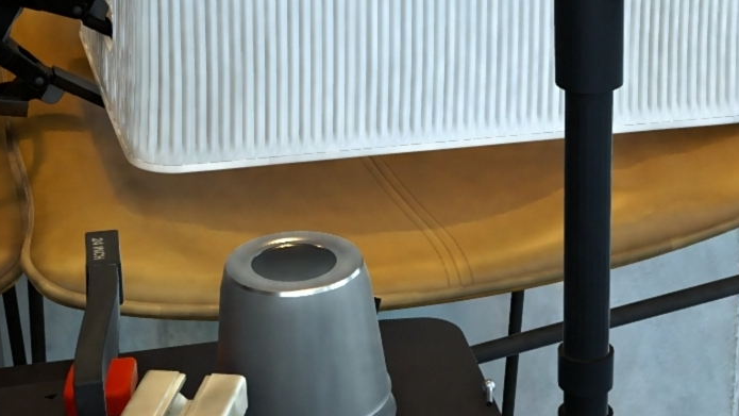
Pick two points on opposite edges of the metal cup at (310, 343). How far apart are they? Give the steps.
Actual span ≈ 6.7 cm
Opposite edges: (216, 363), (379, 330)
Span in pixels = √((379 − 216)² + (363 − 330)²) = 166 px
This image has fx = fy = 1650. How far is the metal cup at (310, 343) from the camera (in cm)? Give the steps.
Distance = focal length × actual span / span in pixels = 1650 × 6.7 / 166 = 66.6 cm
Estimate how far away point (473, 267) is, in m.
0.890
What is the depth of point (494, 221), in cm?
92.7
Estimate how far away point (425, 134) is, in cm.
91.9
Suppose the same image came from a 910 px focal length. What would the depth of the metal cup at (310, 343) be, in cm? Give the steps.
Distance = focal length × actual span / span in pixels = 910 × 6.7 / 166 = 36.7 cm
